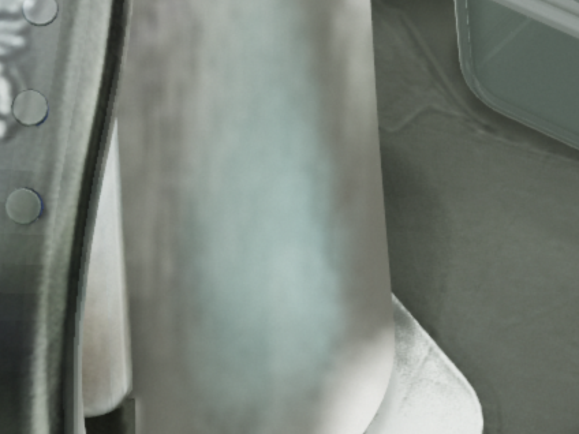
(1) Estimate how far from the lens the silver electric kettle located at (154, 380) is.
A) 15.4 inches
B) 24.2 inches
Solution: B)
(2) Work out how far the spot at pixel (269, 115) is from the camera's viewpoint.
A) 44.6 inches
B) 23.1 inches
C) 86.3 inches
D) 166.7 inches
Solution: B)
(3) Distance of the spot at pixel (288, 73) relative to the silver electric kettle located at (154, 380)?
A) 3.3 inches
B) 6.5 inches
Solution: A)
(4) What distance is the spot at pixel (183, 55) from the camera at?
A) 22.2 inches
B) 4.3 inches
C) 7.5 inches
D) 12.9 inches
Solution: A)
